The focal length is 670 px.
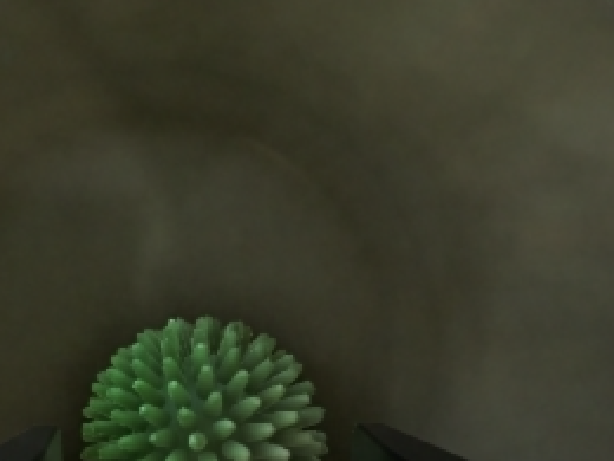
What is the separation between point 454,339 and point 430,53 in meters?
0.054

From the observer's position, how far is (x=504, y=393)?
130mm

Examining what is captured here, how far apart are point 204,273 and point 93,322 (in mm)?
26

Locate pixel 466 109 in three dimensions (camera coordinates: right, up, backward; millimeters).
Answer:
(25, 19, -129)

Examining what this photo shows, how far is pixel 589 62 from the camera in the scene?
11.1cm

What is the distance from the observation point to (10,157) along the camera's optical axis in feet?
0.439

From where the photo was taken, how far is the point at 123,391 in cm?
10.6

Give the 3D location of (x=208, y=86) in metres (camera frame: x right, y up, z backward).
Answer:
(-0.021, 0.029, -0.144)

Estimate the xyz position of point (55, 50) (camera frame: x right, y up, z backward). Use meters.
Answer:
(-0.048, 0.035, -0.129)

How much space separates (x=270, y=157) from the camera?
15.0 centimetres

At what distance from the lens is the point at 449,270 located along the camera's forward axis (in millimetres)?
143

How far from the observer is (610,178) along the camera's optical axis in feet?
0.376

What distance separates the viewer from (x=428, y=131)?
13.6 centimetres

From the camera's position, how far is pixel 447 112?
0.431 ft
